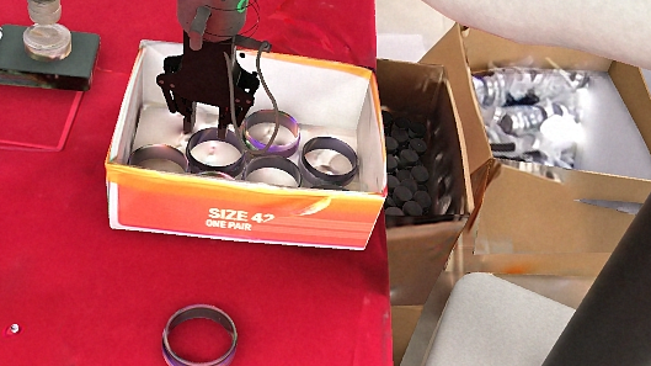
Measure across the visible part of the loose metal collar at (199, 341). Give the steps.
Actual size: about 7.2 cm
Edges: (162, 341), (237, 341)
Size in pixels = 237 - 162 = 75 px
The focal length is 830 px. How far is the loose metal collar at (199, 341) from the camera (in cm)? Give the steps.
Depth = focal length * actual size / size in pixels = 830 * 7.2 / 75 = 79.7 cm
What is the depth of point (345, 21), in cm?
126.9
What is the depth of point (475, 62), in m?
2.02
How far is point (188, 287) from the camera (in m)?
0.88
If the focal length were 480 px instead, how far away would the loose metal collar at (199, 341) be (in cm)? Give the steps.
Depth = focal length * actual size / size in pixels = 480 * 7.2 / 75 = 46.1 cm
